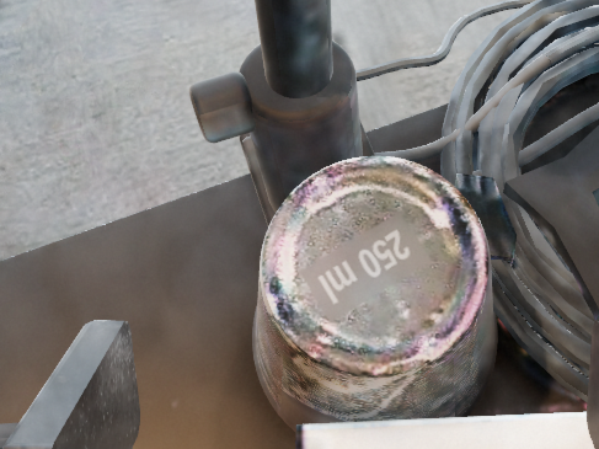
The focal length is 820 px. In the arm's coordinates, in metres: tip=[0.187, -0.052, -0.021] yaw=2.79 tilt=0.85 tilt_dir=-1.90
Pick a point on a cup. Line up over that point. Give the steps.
Cup: pixel (396, 306)
Where the gripper would land: (376, 422)
Gap right in the picture: about 0.005 m
Gap up in the picture: about 0.020 m
Picture right, in the arm's axes = (cos(yaw), sin(yaw)) = (cos(2.79), sin(2.79)) = (-0.939, 0.344)
Picture up, in the arm's axes = (-sin(yaw), cos(yaw)) = (-0.344, -0.939)
Move = gap right * picture right + gap up * picture up = 0.005 * (-0.939, 0.344) + 0.020 * (-0.344, -0.939) = (-0.012, -0.017) m
Goal = tip + move = (0.187, -0.052) + (-0.012, -0.017) = (0.175, -0.069) m
Length of the move = sqrt((-0.012)^2 + (-0.017)^2) = 0.021 m
Lined up to begin with (within 0.02 m)? 0.021 >= 0.02, so no
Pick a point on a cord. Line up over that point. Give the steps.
Cord: pixel (578, 44)
Where the gripper would land: (376, 422)
Gap right in the picture: about 0.073 m
Gap up in the picture: about 0.145 m
Picture right, in the arm's axes = (cos(yaw), sin(yaw)) = (cos(2.79), sin(2.79)) = (-0.939, 0.344)
Picture up, in the arm's axes = (-sin(yaw), cos(yaw)) = (-0.344, -0.939)
Move = gap right * picture right + gap up * picture up = 0.073 * (-0.939, 0.344) + 0.145 * (-0.344, -0.939) = (-0.118, -0.111) m
Goal = tip + move = (0.187, -0.052) + (-0.118, -0.111) = (0.069, -0.163) m
Length of the move = sqrt((-0.118)^2 + (-0.111)^2) = 0.162 m
Lined up to begin with (within 0.02 m)? 0.162 >= 0.02, so no
